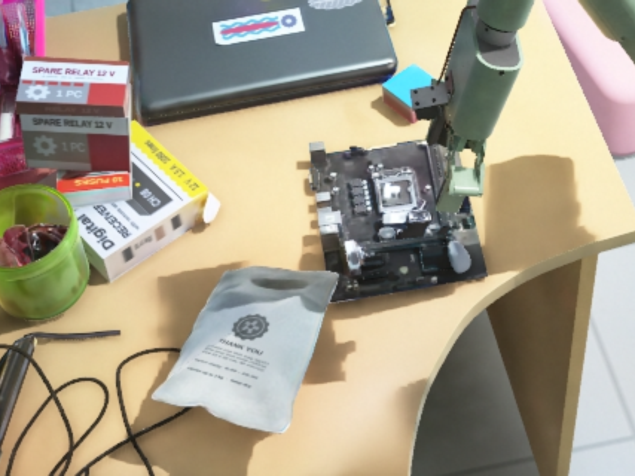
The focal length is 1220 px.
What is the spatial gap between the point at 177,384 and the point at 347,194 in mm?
361

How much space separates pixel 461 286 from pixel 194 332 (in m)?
0.314

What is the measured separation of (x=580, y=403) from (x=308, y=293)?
100.9 cm

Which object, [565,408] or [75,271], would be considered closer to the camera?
[75,271]

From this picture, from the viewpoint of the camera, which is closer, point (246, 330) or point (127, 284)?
point (246, 330)

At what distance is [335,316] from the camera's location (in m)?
1.369

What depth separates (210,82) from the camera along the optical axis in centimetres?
157.9

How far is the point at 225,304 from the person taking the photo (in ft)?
4.186

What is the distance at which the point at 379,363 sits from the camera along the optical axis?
1324mm

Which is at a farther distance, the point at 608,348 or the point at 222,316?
the point at 608,348

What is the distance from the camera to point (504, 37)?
1072mm

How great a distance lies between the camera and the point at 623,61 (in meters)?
2.359

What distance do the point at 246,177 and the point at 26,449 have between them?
1.409ft

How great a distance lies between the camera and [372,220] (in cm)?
144.0

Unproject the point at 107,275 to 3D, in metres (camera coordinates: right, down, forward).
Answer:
(-0.244, 0.044, 1.420)

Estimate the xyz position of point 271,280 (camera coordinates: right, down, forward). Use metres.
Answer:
(-0.049, 0.045, 1.287)

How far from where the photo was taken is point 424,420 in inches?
83.96
